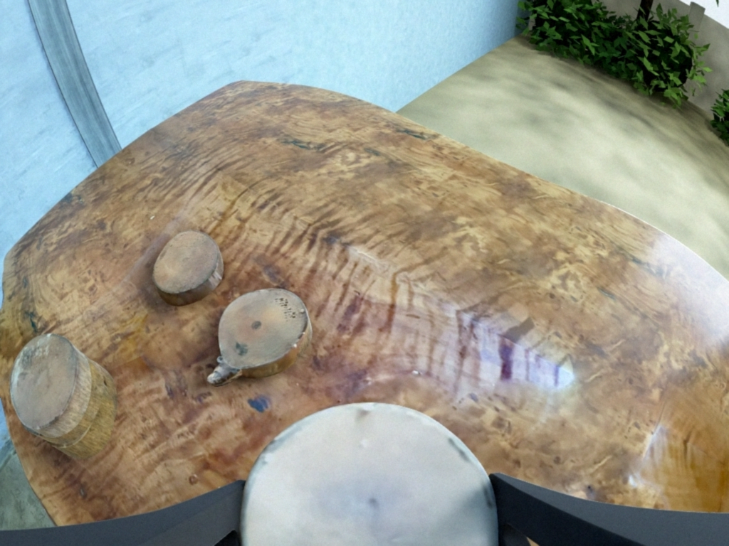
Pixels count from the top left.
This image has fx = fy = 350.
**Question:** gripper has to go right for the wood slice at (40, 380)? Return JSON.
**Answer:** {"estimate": false}

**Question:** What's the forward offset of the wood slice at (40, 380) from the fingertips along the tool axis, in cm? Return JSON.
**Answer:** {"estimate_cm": 8}

